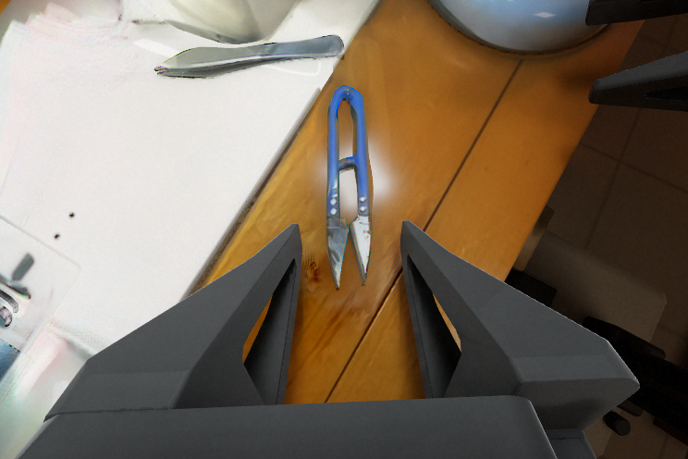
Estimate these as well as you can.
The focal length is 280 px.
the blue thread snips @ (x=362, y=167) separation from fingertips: 49 mm
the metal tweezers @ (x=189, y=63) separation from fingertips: 131 mm
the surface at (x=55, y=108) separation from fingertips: 182 mm
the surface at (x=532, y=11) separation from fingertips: 151 mm
